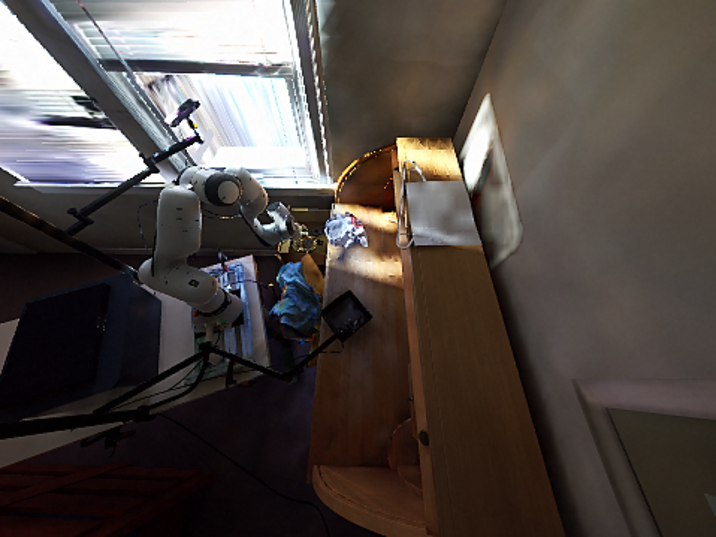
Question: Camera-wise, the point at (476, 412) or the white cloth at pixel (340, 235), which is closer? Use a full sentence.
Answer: Comparing how far the point at (476, 412) and the white cloth at pixel (340, 235) are from the camera, the nearer is the point at (476, 412).

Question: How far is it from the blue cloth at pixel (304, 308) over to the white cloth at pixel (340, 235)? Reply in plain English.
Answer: Straight-line distance, the blue cloth at pixel (304, 308) to the white cloth at pixel (340, 235): 40.8 centimetres.

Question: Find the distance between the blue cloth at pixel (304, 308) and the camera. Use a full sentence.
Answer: The blue cloth at pixel (304, 308) has a depth from the camera of 109.0 centimetres.

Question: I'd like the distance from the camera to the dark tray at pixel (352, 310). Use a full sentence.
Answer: The range from the camera to the dark tray at pixel (352, 310) is 107.7 centimetres.

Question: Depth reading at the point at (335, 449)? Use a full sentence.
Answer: Along the camera's viewing axis, the point at (335, 449) is 84.9 centimetres out.

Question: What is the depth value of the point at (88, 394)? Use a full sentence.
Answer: Seen from the camera, the point at (88, 394) lies at a depth of 74.4 centimetres.

